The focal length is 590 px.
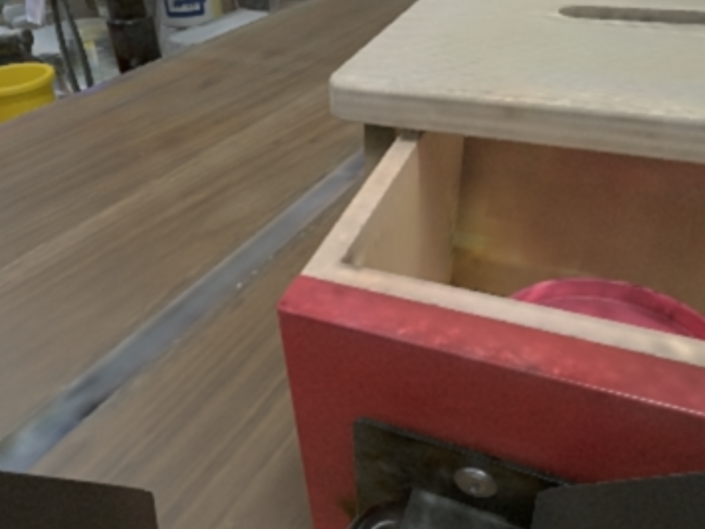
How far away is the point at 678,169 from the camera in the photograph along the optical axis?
0.176 meters

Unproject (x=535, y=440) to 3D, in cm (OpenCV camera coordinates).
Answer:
(2.9, 2.8, 9.3)

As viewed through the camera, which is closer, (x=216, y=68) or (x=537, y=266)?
(x=537, y=266)

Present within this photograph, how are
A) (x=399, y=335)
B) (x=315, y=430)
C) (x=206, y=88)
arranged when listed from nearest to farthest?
(x=399, y=335) < (x=315, y=430) < (x=206, y=88)

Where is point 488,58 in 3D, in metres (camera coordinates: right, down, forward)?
(0.033, -0.050, 0.148)

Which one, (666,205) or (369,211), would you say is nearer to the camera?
(369,211)

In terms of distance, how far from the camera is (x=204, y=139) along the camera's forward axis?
0.389 meters

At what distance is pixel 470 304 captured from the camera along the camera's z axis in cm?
9.6

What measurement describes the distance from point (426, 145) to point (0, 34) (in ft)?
2.507

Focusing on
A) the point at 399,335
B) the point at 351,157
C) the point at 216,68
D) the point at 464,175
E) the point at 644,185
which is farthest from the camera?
the point at 216,68

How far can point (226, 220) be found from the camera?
305mm

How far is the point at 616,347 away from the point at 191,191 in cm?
28.1

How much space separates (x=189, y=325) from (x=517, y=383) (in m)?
0.177

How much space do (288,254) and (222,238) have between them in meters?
0.037

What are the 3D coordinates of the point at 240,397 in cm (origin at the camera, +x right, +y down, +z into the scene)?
(-4.0, 4.7, 20.7)

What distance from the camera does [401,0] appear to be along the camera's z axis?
67.5 centimetres

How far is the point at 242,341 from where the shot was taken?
0.231 m

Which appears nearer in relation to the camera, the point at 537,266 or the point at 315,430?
the point at 315,430

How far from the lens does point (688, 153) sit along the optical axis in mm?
120

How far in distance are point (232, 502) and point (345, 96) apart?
0.394 ft

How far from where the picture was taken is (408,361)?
0.093m

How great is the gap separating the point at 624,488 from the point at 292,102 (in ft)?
1.321

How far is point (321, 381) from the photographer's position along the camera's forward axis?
10.5 cm
